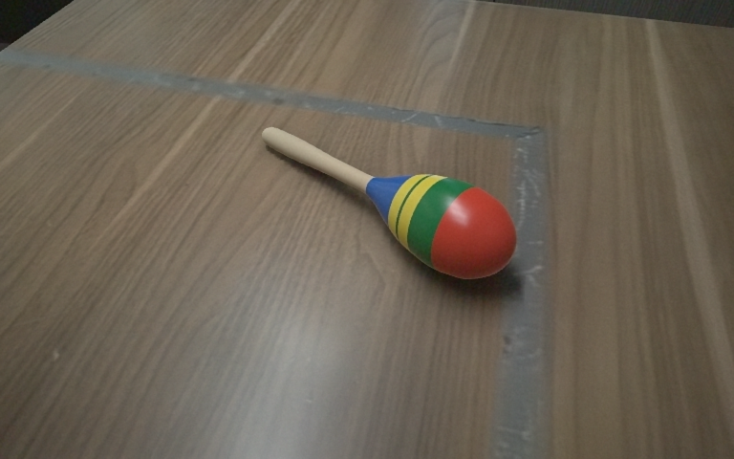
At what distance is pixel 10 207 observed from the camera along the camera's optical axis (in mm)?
349

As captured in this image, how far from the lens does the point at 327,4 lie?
0.554 metres

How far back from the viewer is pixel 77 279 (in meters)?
0.309

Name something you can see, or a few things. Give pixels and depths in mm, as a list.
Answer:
- toy maraca (467, 214): 276 mm

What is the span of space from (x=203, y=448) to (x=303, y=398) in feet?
0.158

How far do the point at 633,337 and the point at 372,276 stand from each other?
0.138m

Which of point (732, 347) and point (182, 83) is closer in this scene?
point (732, 347)

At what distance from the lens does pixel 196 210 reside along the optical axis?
34.7 centimetres

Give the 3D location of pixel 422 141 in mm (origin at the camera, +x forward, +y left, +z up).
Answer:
(398, -40, 63)

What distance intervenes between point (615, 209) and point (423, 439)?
0.197 meters

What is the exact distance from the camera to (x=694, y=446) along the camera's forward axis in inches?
9.63

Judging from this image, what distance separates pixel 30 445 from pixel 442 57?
1.313ft

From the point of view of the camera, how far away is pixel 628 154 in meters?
0.388

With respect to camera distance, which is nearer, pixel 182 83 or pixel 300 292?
pixel 300 292

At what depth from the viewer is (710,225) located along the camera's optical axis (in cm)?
34.0

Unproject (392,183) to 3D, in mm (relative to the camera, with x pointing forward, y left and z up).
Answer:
(313, -14, 26)

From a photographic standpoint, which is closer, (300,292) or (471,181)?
(300,292)

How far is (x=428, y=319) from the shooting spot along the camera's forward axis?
291mm
